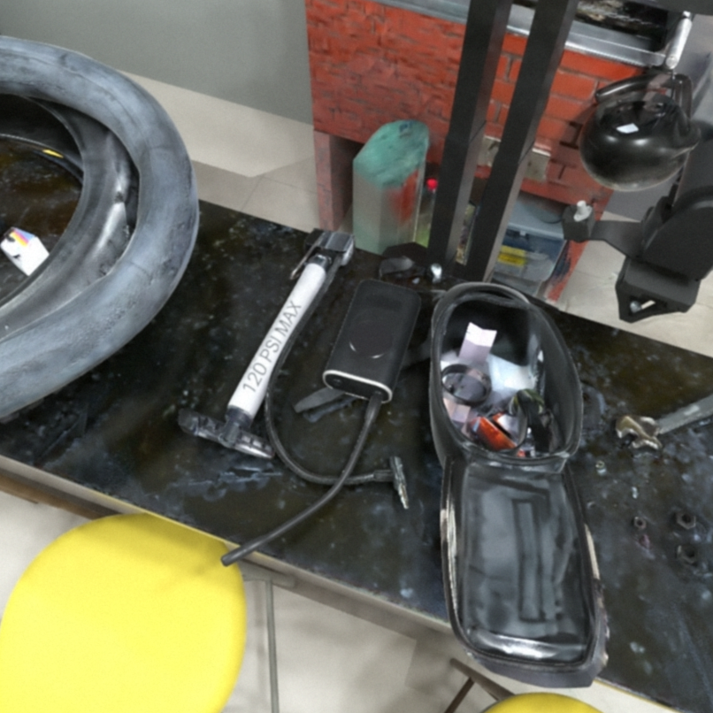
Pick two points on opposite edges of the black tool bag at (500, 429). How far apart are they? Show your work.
Actual size ≈ 38.3 cm
Endpoints: (472, 282), (550, 688)
Size in the image = sqrt((550 - 472)^2 + (688 - 282)^2) = 413 px
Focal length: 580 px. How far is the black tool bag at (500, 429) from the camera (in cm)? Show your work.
Depth = focal length * actual size / size in the image = 580 * 38.3 / 413 = 53.8 cm
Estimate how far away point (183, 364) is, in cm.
67.5
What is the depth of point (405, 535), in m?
0.60
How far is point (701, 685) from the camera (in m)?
0.55
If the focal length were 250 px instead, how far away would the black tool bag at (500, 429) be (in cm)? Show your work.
Depth = focal length * actual size / size in the image = 250 * 38.3 / 413 = 23.2 cm
